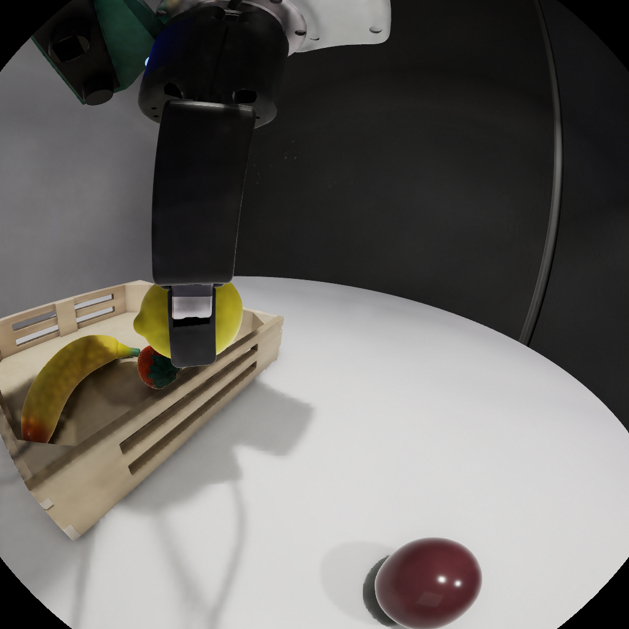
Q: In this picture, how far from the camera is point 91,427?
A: 0.155 metres
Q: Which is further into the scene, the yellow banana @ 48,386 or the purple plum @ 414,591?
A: the yellow banana
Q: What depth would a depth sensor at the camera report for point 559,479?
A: 0.154 metres
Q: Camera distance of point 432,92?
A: 0.686 metres
